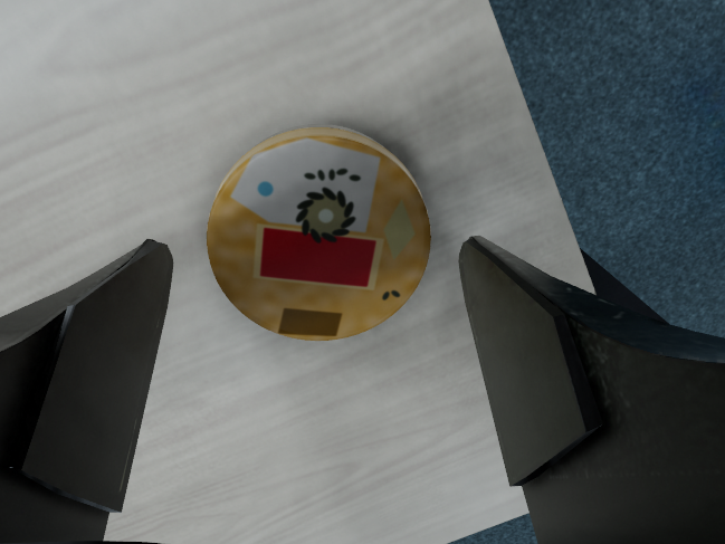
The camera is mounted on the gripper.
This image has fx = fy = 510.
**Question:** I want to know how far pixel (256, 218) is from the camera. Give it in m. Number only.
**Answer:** 0.151

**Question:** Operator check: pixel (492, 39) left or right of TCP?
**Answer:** right

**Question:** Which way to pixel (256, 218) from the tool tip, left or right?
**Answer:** left

